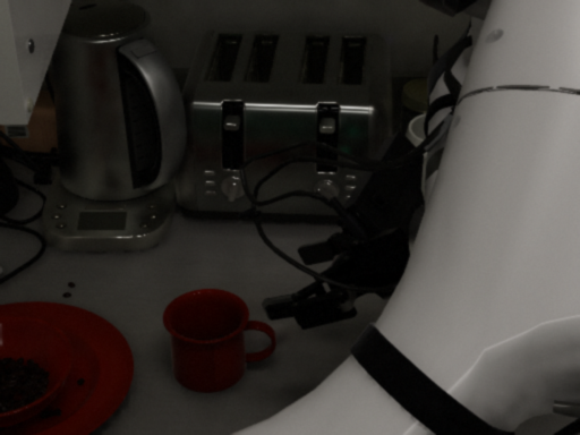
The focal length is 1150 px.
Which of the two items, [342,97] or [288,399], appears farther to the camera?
[342,97]

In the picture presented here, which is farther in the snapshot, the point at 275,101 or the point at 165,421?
the point at 275,101

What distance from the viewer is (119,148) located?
1453 mm

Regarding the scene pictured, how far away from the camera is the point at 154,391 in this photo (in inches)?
48.36

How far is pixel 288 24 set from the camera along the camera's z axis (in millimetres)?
1601

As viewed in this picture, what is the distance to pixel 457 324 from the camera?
39.9 centimetres

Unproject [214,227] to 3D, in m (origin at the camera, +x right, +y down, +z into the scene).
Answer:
(-0.097, 0.012, 1.484)

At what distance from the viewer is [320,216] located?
147.3 cm

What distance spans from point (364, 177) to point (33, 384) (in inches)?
17.47

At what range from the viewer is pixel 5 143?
1.630 metres

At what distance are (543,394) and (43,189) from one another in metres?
1.235

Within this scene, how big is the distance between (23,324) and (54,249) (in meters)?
0.213

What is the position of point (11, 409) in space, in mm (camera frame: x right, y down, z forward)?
(-285, 197, 1176)

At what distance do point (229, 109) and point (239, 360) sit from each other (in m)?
0.345

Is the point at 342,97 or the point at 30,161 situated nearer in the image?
the point at 342,97

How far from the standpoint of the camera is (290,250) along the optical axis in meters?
1.438

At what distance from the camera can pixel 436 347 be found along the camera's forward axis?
400 mm

